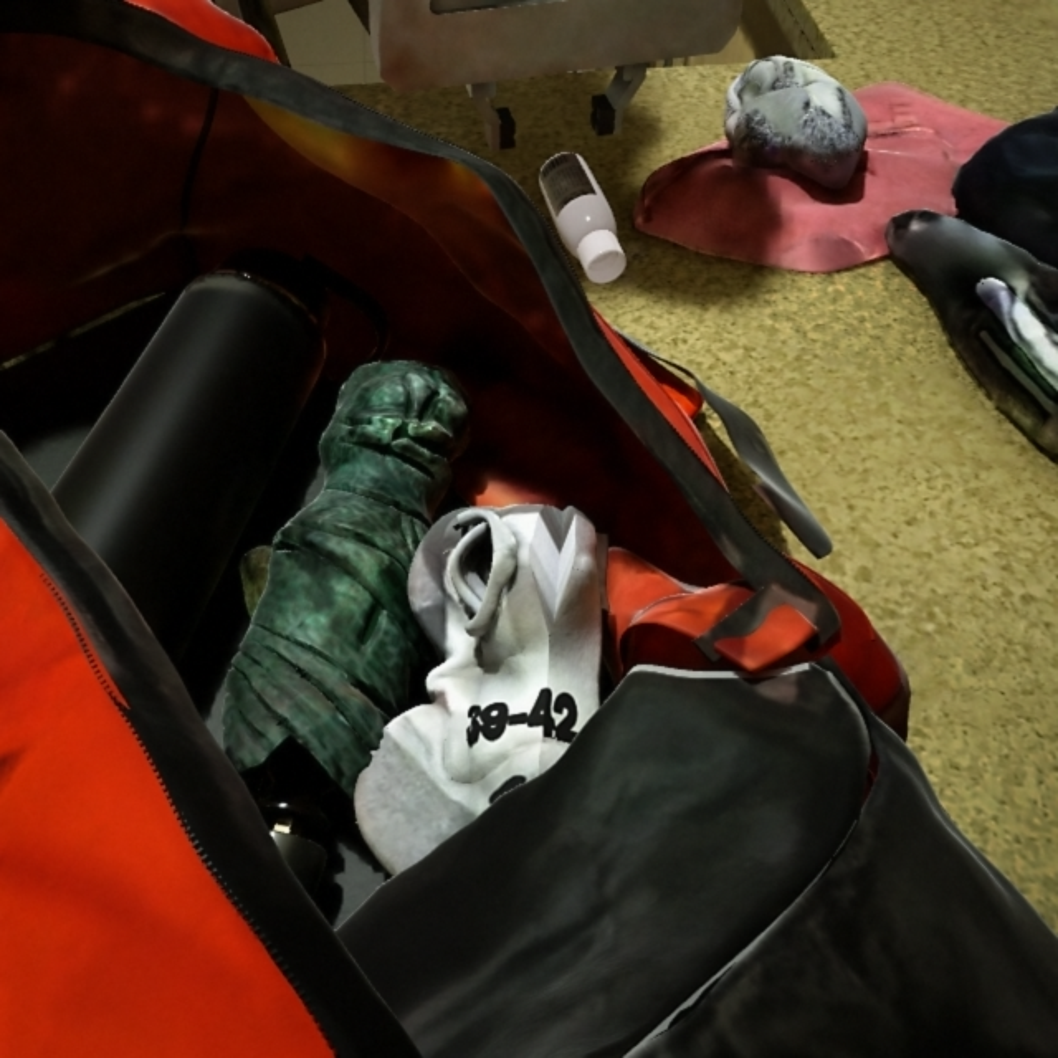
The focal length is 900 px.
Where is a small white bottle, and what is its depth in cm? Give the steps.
Position in the image: (564, 181)
Endpoints: (550, 214), (599, 189)
Span in pixels = √((599 - 550)² + (214 - 189)²) = 55 px
Real span ≈ 3.3 cm
Distance = focal length · real span / span in pixels = 900 · 3.3 / 55 = 54.0 cm
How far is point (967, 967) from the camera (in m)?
0.205
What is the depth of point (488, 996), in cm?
20.9
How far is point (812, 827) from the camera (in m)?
0.231
